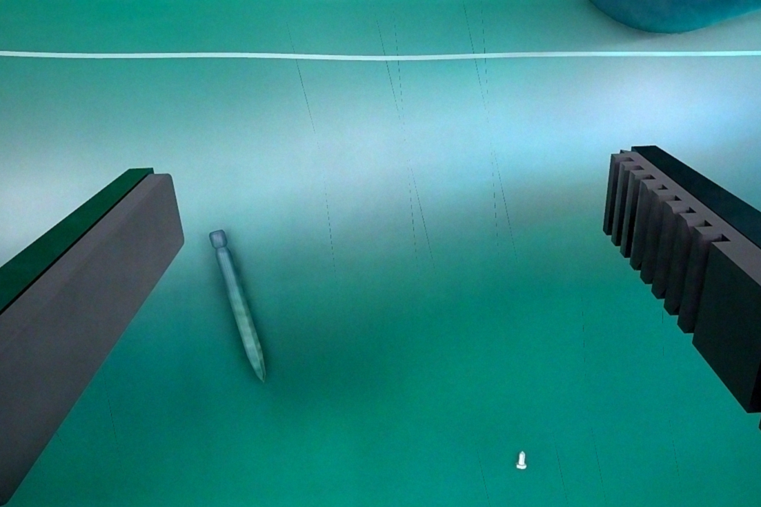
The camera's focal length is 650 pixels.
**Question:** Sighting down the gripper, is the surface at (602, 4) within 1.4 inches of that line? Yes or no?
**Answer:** No.

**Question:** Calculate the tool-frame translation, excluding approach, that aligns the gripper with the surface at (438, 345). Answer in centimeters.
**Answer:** Right 1.5 centimeters, down 7.6 centimeters.

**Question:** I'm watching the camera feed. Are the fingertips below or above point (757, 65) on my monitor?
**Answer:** Below.

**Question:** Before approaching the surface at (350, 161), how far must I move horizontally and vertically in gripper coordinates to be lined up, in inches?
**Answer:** Left 0.5 inches, down 0.8 inches.

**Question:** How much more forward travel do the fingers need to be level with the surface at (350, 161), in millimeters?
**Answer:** 93 millimeters.

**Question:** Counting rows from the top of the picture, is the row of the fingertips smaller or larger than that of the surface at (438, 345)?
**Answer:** Smaller.

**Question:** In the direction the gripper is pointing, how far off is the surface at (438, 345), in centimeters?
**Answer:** 7.8 centimeters.

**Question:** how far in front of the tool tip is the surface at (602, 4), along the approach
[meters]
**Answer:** 0.099 meters.

